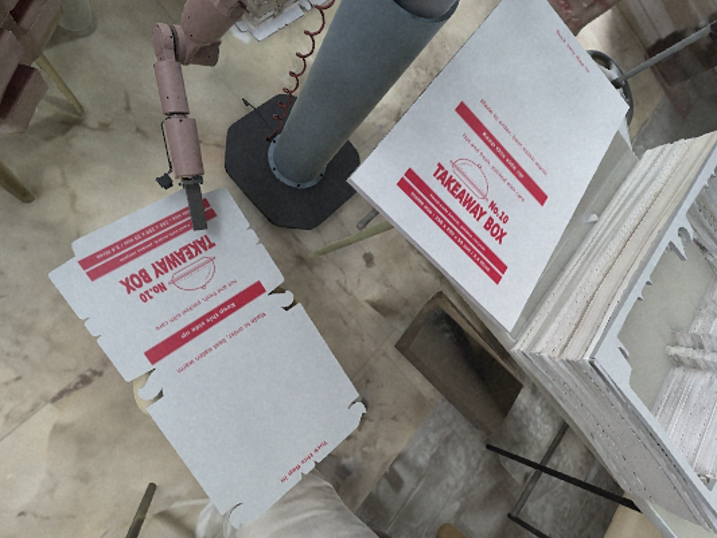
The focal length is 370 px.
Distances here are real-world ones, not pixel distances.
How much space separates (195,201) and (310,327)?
35.2 centimetres

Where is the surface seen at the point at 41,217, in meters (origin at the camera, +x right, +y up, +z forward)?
(-0.899, 0.146, 1.006)

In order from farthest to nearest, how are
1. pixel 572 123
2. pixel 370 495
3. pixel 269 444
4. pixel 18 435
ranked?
pixel 370 495, pixel 18 435, pixel 572 123, pixel 269 444

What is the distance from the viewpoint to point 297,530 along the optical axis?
0.834m

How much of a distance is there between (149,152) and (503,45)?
103.2cm

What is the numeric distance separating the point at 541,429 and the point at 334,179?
4.559ft

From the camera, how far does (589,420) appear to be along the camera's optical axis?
675 mm

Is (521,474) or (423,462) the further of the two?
(521,474)

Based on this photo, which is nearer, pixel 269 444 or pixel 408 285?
pixel 269 444

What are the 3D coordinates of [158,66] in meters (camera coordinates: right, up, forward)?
(-0.355, 0.357, 0.638)

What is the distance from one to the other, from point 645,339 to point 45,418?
4.893 feet

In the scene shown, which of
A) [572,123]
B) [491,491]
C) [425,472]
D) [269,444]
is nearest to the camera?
[269,444]

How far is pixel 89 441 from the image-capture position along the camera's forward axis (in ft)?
3.240

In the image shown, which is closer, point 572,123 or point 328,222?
point 572,123

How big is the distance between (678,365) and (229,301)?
994mm

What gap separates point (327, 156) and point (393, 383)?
2.778 ft

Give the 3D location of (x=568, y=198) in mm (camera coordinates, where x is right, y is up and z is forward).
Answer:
(426, 144, 773)

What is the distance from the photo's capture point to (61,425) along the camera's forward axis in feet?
3.171

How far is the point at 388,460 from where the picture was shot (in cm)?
133.9

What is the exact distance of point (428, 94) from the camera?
66.0 centimetres

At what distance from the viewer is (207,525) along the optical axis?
1.079 metres

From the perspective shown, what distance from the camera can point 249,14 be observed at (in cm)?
127.9

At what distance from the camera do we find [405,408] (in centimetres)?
139.4
